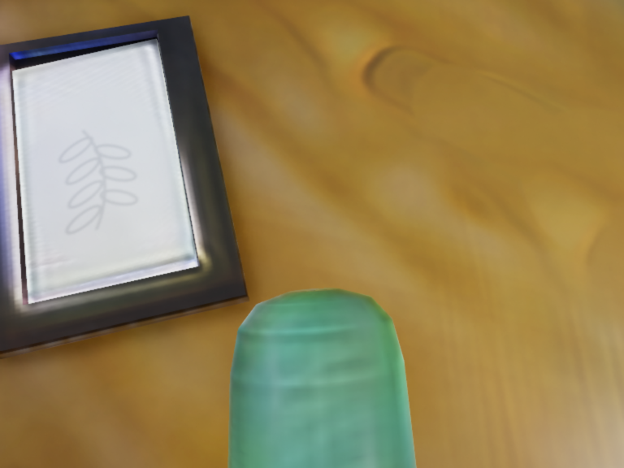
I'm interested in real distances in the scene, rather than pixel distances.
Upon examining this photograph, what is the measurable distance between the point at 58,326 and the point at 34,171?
74 millimetres

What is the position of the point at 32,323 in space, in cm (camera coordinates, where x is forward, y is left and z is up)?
(16.6, 11.4, -3.7)

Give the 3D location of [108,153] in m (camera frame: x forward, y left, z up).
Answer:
(0.191, 0.096, 0.038)

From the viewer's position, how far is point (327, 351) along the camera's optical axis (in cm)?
7.8

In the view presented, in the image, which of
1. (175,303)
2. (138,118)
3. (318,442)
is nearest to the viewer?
(318,442)

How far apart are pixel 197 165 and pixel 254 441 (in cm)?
14.0

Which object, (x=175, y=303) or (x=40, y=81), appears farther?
(x=40, y=81)

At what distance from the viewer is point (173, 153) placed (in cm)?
19.2

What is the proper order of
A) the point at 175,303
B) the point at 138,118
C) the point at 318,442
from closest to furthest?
1. the point at 318,442
2. the point at 175,303
3. the point at 138,118

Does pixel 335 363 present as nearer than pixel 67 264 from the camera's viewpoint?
Yes

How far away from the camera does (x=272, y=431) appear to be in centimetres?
7.4

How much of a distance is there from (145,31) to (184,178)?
8.7 centimetres

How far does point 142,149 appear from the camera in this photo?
192mm

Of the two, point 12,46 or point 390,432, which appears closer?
point 390,432

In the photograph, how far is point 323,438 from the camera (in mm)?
72

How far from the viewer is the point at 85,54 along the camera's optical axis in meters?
0.20

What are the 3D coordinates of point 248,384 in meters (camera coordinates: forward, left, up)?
(0.080, 0.013, -0.030)

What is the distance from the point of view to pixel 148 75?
0.20m

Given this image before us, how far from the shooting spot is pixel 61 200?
0.18 meters

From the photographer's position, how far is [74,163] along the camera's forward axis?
0.19m

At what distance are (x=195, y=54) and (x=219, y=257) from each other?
4.25 inches

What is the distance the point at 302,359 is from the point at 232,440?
0.02 m

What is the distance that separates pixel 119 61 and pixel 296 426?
203 mm
